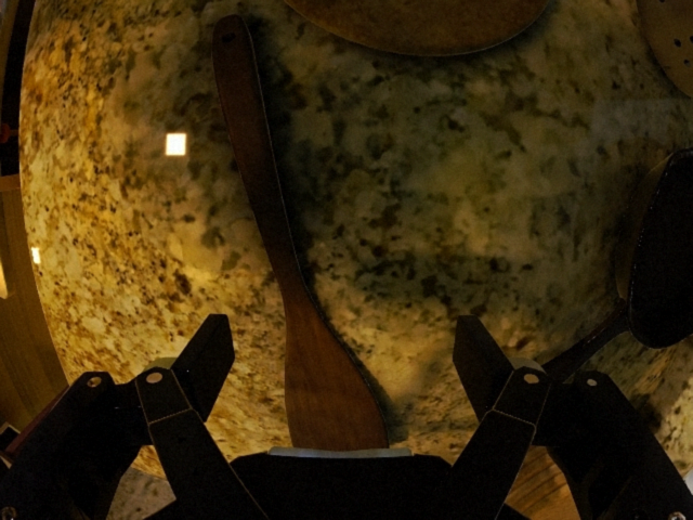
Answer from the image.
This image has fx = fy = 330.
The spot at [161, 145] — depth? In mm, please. 171mm
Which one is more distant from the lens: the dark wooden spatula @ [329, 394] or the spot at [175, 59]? the dark wooden spatula @ [329, 394]
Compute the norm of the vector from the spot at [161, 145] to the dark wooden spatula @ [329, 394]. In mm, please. 195mm
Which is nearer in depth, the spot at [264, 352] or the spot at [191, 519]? the spot at [191, 519]
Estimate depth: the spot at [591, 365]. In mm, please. 216mm
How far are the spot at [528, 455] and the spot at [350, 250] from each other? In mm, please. 228mm
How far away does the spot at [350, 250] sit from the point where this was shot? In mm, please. 190mm
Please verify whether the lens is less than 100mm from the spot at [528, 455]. no
